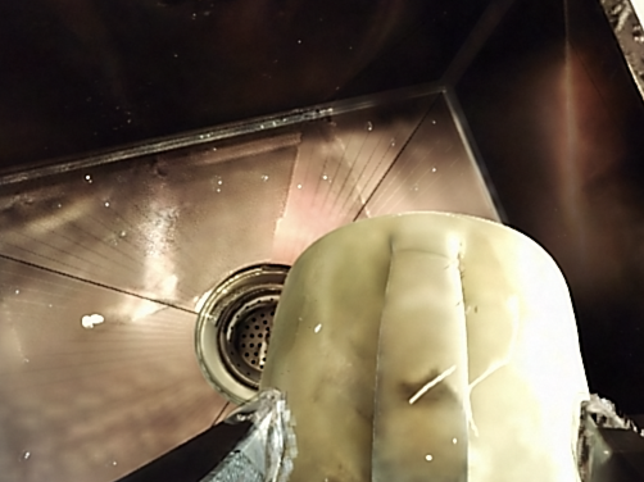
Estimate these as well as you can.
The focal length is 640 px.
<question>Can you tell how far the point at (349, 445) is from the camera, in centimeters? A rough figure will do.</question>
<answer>The point at (349, 445) sits 13cm from the camera.</answer>
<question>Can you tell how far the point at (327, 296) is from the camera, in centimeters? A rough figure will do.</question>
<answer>The point at (327, 296) sits 15cm from the camera.</answer>
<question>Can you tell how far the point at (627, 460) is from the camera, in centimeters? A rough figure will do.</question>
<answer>The point at (627, 460) sits 8cm from the camera.</answer>
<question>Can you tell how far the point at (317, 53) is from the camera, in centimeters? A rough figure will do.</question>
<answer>The point at (317, 53) sits 48cm from the camera.</answer>
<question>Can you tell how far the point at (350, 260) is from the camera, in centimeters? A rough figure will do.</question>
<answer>The point at (350, 260) sits 15cm from the camera.</answer>
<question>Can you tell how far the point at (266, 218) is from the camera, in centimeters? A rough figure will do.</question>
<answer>The point at (266, 218) sits 53cm from the camera.</answer>
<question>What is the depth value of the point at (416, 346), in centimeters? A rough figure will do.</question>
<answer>The point at (416, 346) has a depth from the camera of 9cm.</answer>
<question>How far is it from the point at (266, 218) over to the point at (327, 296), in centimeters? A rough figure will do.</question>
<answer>The real-world distance between the point at (266, 218) and the point at (327, 296) is approximately 39cm.</answer>
